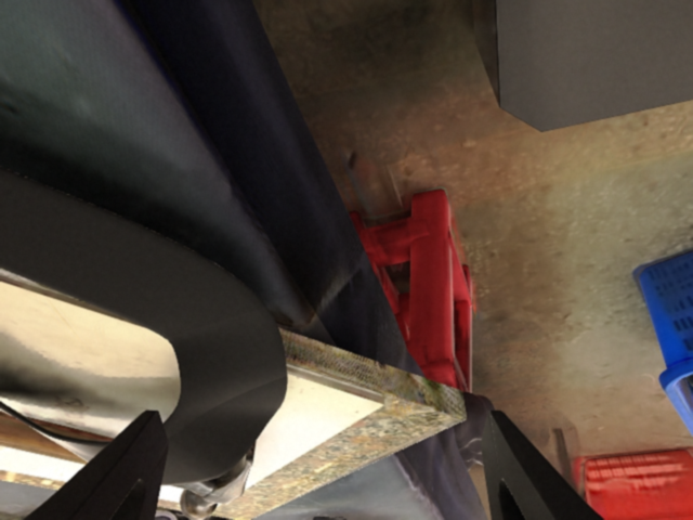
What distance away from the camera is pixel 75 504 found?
3.36 inches

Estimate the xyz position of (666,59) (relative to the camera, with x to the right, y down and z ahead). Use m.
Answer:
(0.439, -0.276, 0.677)

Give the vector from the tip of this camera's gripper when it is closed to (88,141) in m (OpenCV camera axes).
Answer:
(-0.094, -0.086, 0.068)

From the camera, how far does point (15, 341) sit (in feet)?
0.838

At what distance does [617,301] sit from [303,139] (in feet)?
4.898

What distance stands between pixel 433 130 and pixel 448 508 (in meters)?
0.716

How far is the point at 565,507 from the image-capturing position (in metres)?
0.085

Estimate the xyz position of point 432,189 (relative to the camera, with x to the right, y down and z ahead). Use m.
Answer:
(0.204, -0.168, 1.167)

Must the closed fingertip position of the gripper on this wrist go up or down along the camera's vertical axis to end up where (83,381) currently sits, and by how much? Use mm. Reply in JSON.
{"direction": "down", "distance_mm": 30}

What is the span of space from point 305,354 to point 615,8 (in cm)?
62.5

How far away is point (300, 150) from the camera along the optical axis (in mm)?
296

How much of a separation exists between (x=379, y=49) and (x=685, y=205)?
86.2cm

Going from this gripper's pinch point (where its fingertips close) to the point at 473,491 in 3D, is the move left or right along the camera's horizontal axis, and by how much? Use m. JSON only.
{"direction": "right", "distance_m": 0.227}

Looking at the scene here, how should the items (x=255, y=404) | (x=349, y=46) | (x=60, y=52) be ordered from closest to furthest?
(x=60, y=52)
(x=255, y=404)
(x=349, y=46)

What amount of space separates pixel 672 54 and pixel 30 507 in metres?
0.991

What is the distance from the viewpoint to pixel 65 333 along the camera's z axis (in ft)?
0.814

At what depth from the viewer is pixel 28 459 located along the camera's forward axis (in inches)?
15.35

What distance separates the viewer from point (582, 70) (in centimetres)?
69.0

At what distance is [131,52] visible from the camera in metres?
0.169

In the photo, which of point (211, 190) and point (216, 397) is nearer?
point (211, 190)

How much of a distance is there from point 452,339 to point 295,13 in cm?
68.3

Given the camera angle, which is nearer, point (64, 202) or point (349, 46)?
point (64, 202)

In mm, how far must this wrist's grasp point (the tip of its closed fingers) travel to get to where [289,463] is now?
303

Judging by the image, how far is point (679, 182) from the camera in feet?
3.779

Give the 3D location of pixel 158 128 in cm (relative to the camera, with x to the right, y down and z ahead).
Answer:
(-7.1, -5.0, 18.6)

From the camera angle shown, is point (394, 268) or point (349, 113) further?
point (394, 268)

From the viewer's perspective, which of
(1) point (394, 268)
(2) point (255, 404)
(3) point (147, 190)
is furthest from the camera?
(1) point (394, 268)
